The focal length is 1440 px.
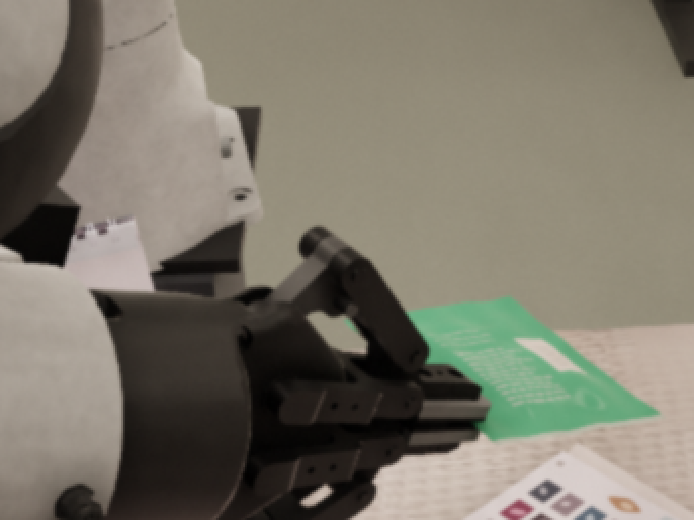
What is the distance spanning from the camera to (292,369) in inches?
17.69

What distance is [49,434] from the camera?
36.7cm

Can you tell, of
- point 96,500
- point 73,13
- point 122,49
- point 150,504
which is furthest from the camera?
point 122,49

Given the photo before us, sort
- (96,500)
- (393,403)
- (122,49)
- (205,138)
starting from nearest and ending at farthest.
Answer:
(96,500)
(393,403)
(122,49)
(205,138)

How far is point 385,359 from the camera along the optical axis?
484 mm

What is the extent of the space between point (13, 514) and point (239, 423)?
0.074 m

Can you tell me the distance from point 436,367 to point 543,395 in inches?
2.20

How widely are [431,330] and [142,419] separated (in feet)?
0.689

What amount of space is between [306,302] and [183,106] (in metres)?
0.426

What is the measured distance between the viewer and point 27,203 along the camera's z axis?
295 millimetres

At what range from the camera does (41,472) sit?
36.6cm

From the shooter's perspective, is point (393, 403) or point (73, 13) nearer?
point (73, 13)

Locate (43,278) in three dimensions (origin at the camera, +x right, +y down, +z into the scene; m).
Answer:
(-0.083, 0.005, 0.394)

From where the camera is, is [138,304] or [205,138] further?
[205,138]

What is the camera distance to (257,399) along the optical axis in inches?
17.58

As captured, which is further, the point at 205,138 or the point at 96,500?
the point at 205,138

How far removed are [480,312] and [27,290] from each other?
0.267 meters

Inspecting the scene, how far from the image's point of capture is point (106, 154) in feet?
2.735

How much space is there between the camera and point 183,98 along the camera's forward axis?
854 mm

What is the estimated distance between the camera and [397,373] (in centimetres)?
48.6

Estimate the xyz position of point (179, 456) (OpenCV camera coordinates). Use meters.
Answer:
(-0.047, 0.055, 0.401)

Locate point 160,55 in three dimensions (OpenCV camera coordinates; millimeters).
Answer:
(-107, -117, 832)

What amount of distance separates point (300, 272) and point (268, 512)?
9.3 centimetres
